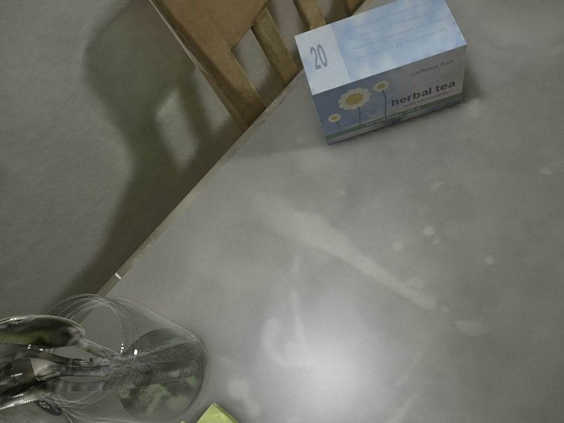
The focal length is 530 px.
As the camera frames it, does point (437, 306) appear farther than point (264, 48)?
No

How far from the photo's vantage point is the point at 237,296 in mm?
461

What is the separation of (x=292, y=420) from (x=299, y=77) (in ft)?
1.072

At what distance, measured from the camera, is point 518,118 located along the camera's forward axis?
46.8 cm

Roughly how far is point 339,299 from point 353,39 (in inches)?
8.55

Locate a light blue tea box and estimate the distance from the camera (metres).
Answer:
(346, 77), 0.432 metres

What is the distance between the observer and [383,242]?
17.74 inches

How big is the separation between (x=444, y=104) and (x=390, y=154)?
0.067 m

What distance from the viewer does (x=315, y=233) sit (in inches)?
18.45

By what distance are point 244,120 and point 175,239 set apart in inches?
6.09

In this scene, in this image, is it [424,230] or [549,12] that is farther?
[549,12]

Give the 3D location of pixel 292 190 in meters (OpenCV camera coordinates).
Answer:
(0.009, -0.019, 0.492)

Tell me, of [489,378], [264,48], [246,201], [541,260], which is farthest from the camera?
[264,48]

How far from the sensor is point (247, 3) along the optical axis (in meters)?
0.520

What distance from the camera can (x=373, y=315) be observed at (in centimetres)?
42.7

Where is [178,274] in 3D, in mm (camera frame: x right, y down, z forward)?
(-94, 57, 484)

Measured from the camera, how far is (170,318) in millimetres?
468

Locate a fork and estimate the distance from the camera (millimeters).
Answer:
[30,378], 319 millimeters

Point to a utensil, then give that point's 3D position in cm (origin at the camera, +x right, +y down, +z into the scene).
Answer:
(71, 335), at (-13.7, 8.1, 34.8)

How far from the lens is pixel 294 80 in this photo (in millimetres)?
545
